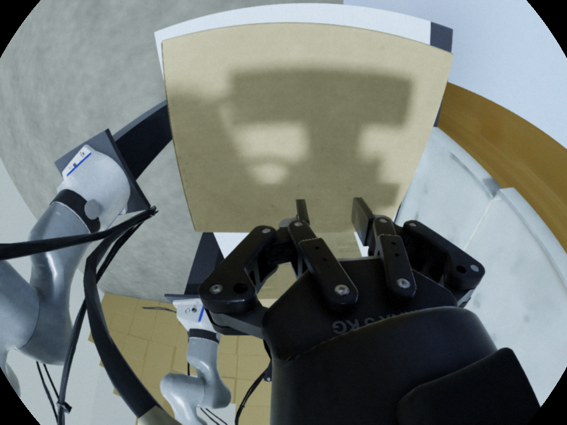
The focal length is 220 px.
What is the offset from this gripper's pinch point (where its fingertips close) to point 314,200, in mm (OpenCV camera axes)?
(-6, -9, 36)

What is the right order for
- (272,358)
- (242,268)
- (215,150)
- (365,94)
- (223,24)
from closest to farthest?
(272,358) < (242,268) < (365,94) < (215,150) < (223,24)

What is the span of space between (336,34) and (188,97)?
11.5 cm

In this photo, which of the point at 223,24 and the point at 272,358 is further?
the point at 223,24

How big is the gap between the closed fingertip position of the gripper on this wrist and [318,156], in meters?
0.044

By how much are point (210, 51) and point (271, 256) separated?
141 millimetres

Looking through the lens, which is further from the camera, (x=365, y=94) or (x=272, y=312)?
(x=365, y=94)

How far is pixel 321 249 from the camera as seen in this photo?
0.317ft

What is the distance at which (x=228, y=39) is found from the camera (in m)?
0.114

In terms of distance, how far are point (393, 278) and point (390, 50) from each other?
5.82 inches

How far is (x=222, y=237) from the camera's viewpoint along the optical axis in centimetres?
52.2

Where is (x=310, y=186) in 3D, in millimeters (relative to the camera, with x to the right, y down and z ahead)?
(24, -23, 198)

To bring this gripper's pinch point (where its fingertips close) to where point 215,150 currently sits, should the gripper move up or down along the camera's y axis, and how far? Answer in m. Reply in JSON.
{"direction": "up", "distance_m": 0.048}

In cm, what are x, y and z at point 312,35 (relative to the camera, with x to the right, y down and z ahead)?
(1.9, -11.6, 11.3)

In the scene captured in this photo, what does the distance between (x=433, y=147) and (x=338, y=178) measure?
0.756ft

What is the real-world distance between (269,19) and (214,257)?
86.0cm

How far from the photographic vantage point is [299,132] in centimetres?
16.3

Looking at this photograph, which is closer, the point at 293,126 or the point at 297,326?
the point at 297,326

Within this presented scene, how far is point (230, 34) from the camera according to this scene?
0.365 feet

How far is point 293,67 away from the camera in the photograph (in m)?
0.129

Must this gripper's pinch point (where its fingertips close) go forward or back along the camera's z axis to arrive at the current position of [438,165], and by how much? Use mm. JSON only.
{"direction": "forward", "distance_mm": 115}

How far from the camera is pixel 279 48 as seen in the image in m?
0.120

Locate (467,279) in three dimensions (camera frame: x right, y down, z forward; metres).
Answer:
(0.085, 0.031, 0.075)

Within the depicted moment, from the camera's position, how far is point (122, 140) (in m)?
0.414

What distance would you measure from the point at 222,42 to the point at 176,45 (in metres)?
0.034

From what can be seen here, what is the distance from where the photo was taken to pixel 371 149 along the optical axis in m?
0.170

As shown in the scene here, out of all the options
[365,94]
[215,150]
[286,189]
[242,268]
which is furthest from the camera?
[286,189]
